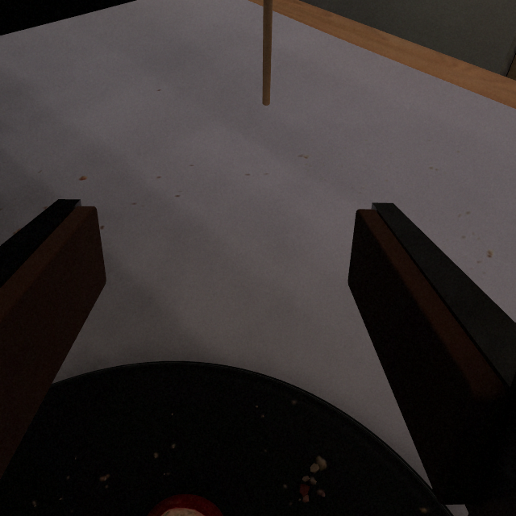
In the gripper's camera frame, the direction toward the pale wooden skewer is up.
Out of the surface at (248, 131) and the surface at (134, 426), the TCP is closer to the surface at (134, 426).
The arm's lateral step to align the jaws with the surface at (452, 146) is 6 inches right.
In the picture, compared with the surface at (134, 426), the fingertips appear higher.
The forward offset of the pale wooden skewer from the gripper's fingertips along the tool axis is 3 inches.
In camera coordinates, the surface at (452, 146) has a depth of 13 inches.
